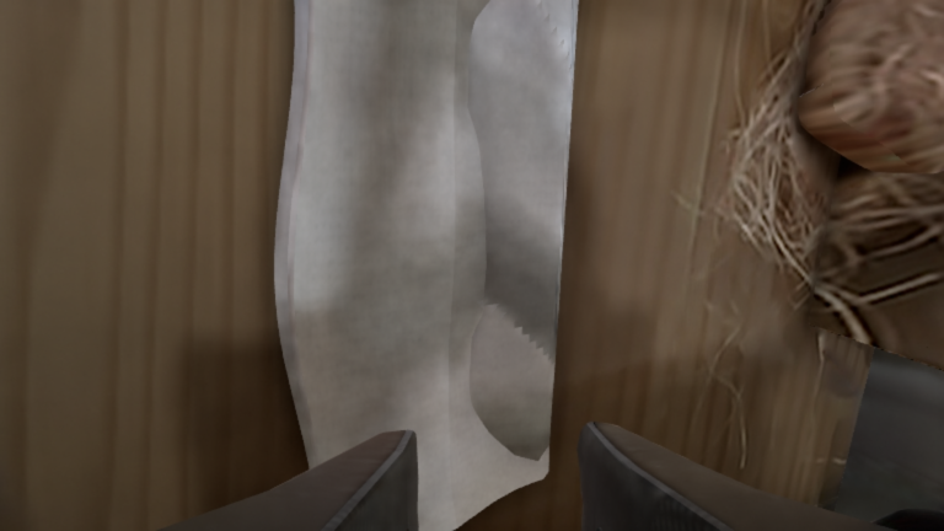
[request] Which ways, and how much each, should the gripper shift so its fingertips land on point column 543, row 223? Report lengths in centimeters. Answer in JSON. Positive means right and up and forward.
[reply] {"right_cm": 1.3, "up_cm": 2.0, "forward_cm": 6.6}
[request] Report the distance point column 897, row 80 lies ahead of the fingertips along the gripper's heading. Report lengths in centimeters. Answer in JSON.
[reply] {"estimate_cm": 9.2}
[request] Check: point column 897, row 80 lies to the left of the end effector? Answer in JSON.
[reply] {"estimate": false}
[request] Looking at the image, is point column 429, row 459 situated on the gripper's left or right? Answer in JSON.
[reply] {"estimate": "left"}
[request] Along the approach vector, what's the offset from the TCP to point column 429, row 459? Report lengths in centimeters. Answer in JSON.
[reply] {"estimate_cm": 5.0}
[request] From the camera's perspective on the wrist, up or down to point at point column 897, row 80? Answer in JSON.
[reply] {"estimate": "up"}
